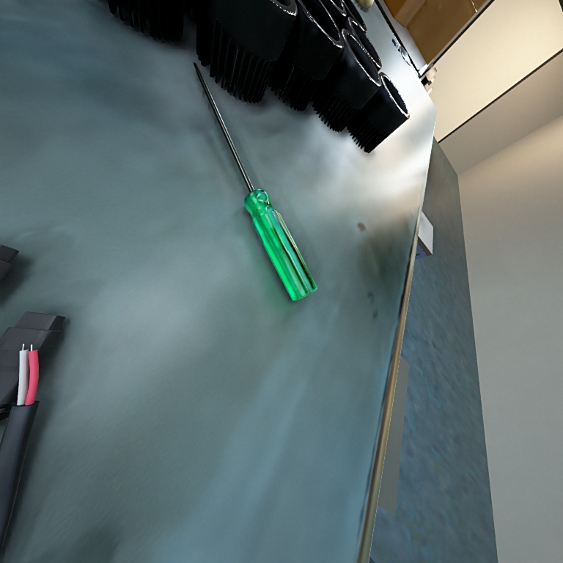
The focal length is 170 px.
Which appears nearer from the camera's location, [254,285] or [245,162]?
[254,285]

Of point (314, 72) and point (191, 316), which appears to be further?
point (314, 72)

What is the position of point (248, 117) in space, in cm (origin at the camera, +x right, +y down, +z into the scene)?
(-2.6, -12.9, 13.2)

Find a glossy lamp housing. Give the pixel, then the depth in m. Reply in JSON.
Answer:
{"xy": [371, 50], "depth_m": 0.204}

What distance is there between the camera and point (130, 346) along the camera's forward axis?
64 mm

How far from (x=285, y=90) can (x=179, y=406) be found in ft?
0.848

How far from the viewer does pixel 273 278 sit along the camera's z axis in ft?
0.343

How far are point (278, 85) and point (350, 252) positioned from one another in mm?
165

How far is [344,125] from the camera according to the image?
204 mm

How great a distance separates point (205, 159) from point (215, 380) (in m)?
0.124

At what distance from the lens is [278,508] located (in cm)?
7.4

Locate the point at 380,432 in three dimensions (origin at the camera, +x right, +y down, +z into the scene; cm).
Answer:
(6.8, 10.3, 11.5)

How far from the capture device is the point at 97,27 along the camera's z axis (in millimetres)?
91

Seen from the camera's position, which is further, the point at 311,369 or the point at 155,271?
the point at 311,369

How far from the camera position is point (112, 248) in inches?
2.73

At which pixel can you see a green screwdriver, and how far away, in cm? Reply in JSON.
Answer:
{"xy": [283, 258], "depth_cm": 9.5}

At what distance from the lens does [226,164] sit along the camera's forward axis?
109mm

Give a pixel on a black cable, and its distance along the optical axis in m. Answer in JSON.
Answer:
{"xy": [26, 405], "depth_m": 0.045}

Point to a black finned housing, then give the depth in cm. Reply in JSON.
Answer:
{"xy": [239, 41], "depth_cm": 10.4}

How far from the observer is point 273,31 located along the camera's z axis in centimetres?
10.3

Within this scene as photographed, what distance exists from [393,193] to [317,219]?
18.5 centimetres
